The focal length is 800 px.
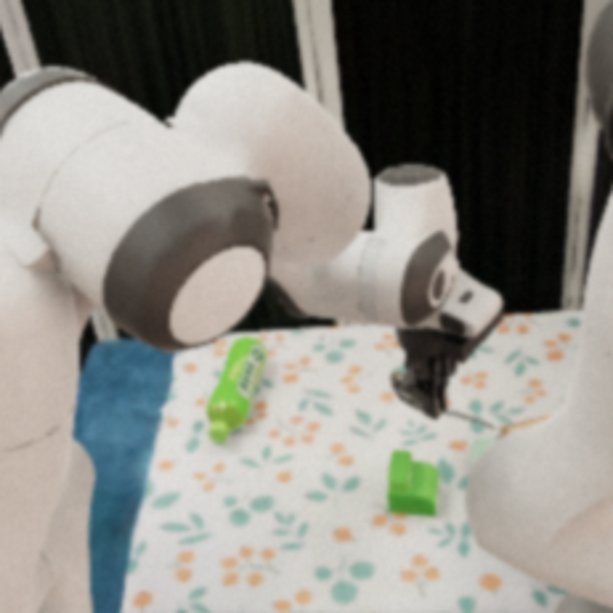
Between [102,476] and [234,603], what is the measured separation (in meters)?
0.32

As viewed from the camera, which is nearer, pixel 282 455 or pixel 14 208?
pixel 14 208

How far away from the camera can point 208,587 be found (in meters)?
0.99

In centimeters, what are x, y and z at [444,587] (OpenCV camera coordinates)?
(16.6, 34.0, 96.1)

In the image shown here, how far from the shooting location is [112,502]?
113.6 centimetres

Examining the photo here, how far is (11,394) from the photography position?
45.0 cm

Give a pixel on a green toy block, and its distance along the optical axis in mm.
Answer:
[415,481], 1058 mm

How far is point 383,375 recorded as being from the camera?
51.62 inches

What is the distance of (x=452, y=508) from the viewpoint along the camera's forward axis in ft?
3.49

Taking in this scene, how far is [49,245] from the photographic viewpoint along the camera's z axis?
0.46 meters

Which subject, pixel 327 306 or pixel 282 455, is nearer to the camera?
pixel 327 306

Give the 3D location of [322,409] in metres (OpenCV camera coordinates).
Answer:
(0.024, 0.164, 1.254)

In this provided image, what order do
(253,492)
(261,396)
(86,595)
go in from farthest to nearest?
1. (261,396)
2. (253,492)
3. (86,595)

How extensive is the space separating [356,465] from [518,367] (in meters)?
0.33

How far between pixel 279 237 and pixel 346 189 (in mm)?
58

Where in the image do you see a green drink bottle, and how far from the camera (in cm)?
[245,367], 127.4 cm

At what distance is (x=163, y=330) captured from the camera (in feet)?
1.40

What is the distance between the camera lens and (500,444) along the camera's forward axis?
0.61 m

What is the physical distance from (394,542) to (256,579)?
183mm
